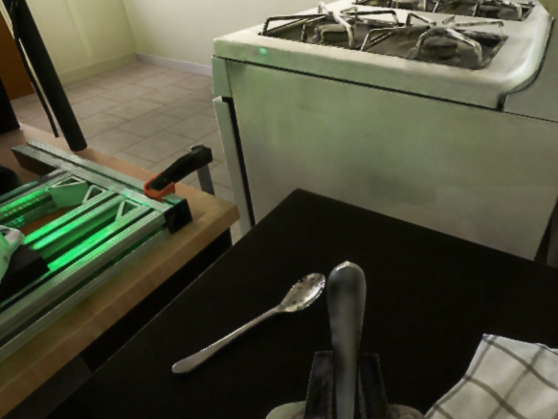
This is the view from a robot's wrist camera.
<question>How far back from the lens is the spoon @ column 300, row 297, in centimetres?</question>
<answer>44.1</answer>
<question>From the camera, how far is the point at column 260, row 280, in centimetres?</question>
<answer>47.2</answer>
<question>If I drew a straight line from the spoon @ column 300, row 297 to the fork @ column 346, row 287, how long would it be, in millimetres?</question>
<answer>314</answer>
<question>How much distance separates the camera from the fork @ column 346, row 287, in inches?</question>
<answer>5.3</answer>
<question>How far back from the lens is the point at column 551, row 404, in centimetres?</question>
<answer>27.7</answer>
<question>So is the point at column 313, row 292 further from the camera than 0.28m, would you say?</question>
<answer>yep</answer>
